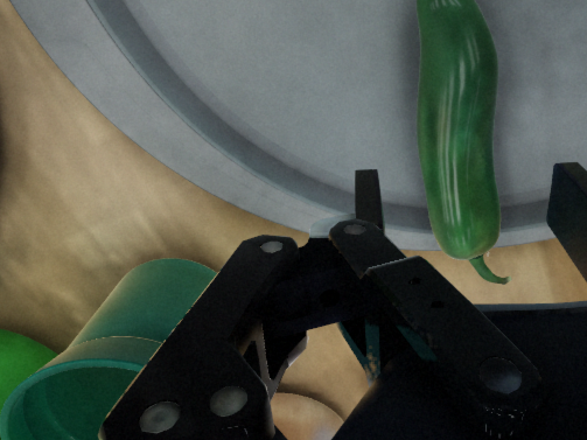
What's the distance from my viewpoint to the small green chili pepper seen at (454, 69) (cm)? Just the number. Answer: 17.1
What's the range from the camera to the spot at (435, 72) (cm)? Just the number. Answer: 17.6
Give the depth of the spot at (188, 322) relative to the camera. (in cm) Just the number. Answer: 9.5
Which one's further back, the spot at (386, 60) or the spot at (114, 399)? Answer: spot at (114, 399)
For this image, determine the depth of the spot at (540, 71). (in cm) Just the number. Answer: 19.5
what is distance of the spot at (565, 155) to the camera
(in cm) Just the number. Answer: 20.9
Distance of the spot at (435, 72) relative to the small green chili pepper seen at (454, 69) (cm)? Just the number. Answer: 0.7
